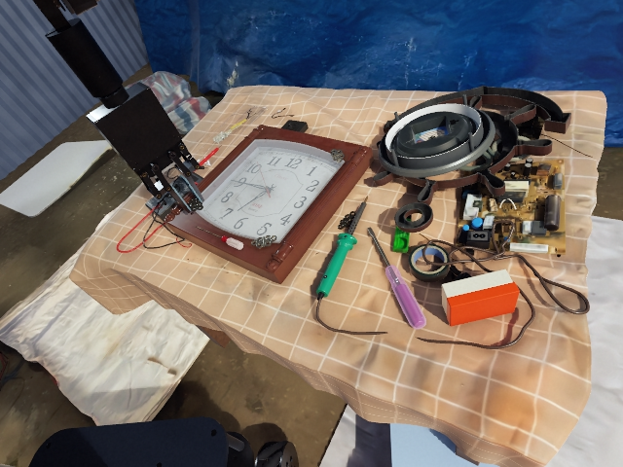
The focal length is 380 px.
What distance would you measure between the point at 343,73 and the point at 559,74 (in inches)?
35.71

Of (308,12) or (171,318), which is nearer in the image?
(171,318)

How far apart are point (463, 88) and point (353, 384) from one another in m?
1.366

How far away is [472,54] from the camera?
56.00 inches

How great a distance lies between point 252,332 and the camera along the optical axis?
22.54 inches

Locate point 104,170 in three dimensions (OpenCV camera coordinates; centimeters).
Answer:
(-118.6, -36.0, 215.6)

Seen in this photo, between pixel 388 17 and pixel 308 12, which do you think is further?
pixel 308 12

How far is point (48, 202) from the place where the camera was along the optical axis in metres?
2.076

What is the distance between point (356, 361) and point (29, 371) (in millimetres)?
1432

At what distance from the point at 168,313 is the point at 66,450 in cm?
54.8

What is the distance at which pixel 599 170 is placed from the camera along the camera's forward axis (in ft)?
4.089

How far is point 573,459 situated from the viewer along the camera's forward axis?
2.593 feet

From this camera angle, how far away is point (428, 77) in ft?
5.087

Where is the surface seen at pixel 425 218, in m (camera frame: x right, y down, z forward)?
(0.174, -0.023, 0.572)

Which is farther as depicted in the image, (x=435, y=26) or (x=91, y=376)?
(x=435, y=26)

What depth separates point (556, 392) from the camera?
0.409 metres

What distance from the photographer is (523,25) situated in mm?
1323
